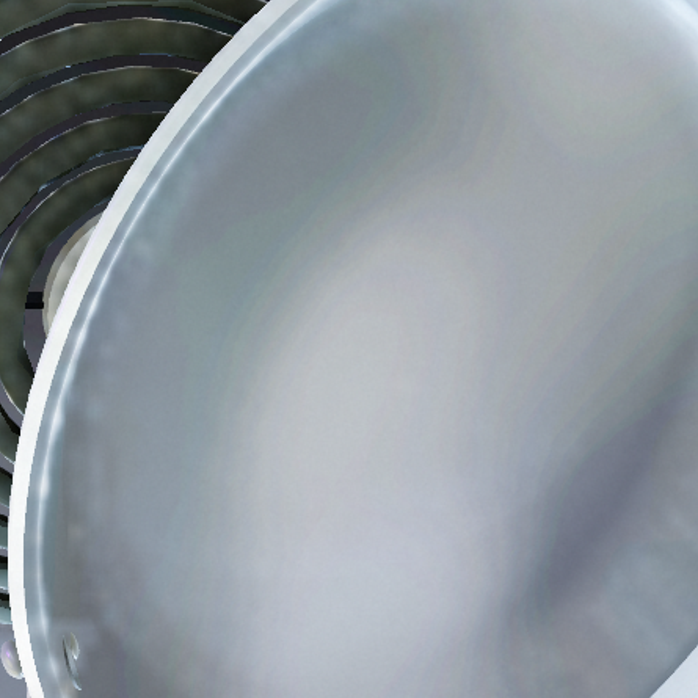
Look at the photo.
- the silver pan at (311, 549) distance along gripper axis: 17.3 cm
- depth reading for the spot at pixel (272, 145): 22.2 cm
- lateral correction for the spot at pixel (199, 148): left
